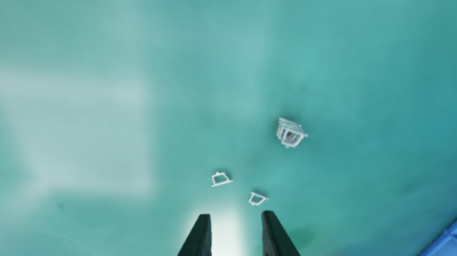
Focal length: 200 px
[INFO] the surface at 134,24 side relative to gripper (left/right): left
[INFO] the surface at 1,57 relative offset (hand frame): left: 0.092 m, up: 0.071 m, forward: 0.020 m
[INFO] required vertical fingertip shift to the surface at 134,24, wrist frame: up: 0.082 m
